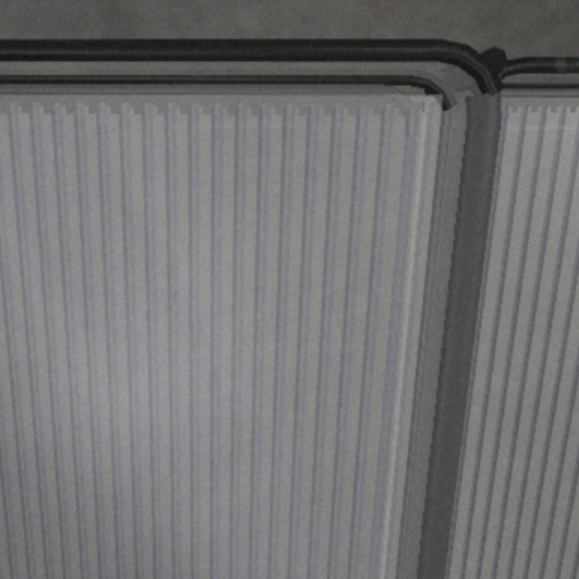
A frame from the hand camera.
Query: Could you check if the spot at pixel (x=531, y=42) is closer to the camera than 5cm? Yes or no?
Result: No
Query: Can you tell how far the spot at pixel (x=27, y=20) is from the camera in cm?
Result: 13.0cm
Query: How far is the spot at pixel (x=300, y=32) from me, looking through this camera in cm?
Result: 13.2cm
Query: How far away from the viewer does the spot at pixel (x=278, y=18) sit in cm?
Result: 13.1cm
